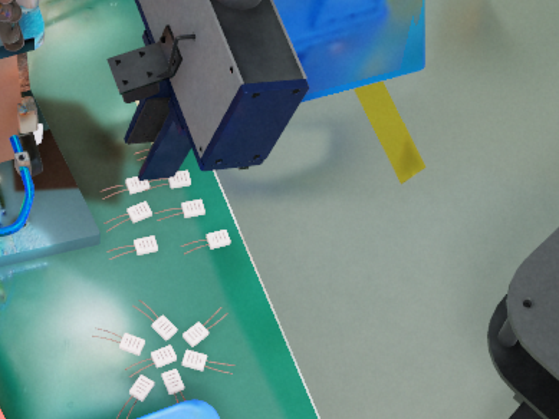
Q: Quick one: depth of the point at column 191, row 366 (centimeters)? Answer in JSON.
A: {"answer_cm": 99.6}
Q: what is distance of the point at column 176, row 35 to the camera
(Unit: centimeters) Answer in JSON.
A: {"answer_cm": 93.1}
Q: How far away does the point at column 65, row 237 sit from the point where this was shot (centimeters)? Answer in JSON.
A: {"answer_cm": 101.9}
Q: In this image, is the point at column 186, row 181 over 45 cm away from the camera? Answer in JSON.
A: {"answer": true}
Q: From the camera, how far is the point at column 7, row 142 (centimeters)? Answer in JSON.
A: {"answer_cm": 102.1}
